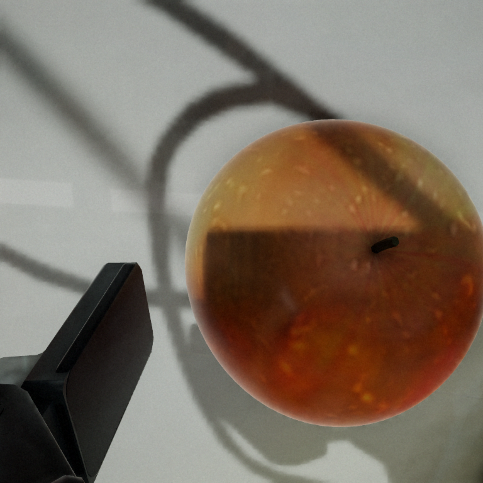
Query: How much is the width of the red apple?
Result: 6 cm
